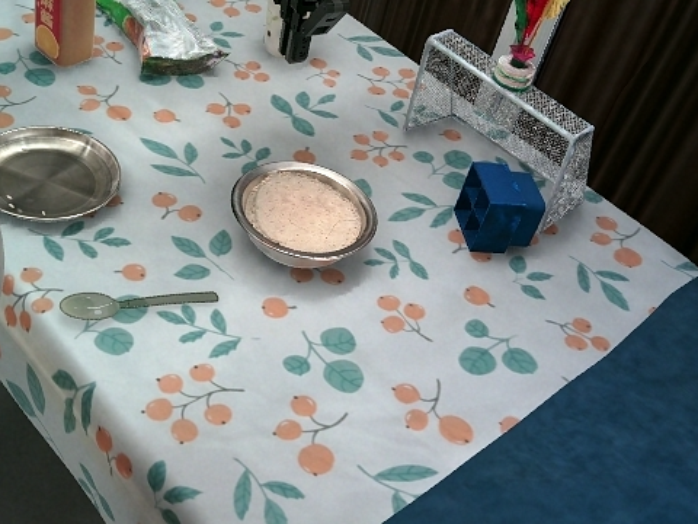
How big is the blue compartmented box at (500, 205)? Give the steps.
Actual span ≈ 8.4 cm
Endpoints: (482, 253), (514, 172)
Apparent span = √((514 - 482)² + (253 - 172)²) = 87 px
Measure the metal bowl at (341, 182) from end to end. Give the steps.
Actual span ≈ 13.4 cm
Endpoints: (234, 214), (376, 214)
Apparent span = 376 - 234 = 142 px
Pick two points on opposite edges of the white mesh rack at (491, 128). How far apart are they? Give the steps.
Actual span ≈ 21.0 cm
Endpoints: (416, 77), (584, 192)
Apparent span = √((584 - 416)² + (192 - 77)²) = 204 px
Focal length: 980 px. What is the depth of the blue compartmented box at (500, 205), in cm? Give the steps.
Distance = focal length · actual span / apparent span = 980 · 8.4 / 87 = 94.6 cm
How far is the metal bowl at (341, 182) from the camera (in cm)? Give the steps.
Distance = focal length · actual span / apparent span = 980 · 13.4 / 142 = 92.5 cm
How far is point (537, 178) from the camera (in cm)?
105.1
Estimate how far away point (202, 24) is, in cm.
116.7
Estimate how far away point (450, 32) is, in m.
1.007
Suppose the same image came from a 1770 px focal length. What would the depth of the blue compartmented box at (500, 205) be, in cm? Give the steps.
Distance = focal length · actual span / apparent span = 1770 · 8.4 / 87 = 170.9 cm
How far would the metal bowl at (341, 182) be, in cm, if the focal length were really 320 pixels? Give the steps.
Distance = focal length · actual span / apparent span = 320 · 13.4 / 142 = 30.2 cm
